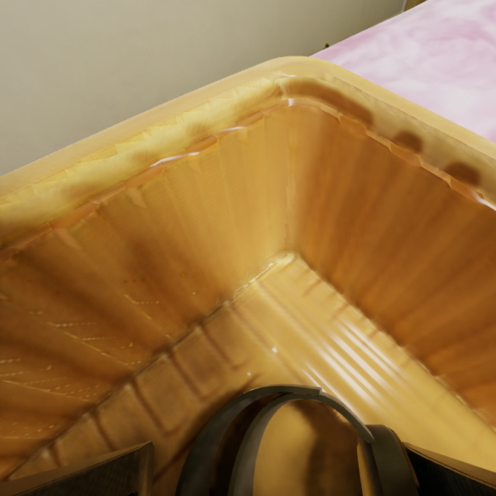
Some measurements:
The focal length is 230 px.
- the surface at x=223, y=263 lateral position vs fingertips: 2 cm to the left
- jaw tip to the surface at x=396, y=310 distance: 7 cm
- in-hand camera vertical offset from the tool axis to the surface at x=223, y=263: 6 cm up
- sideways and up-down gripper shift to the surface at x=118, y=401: 6 cm to the left, 1 cm up
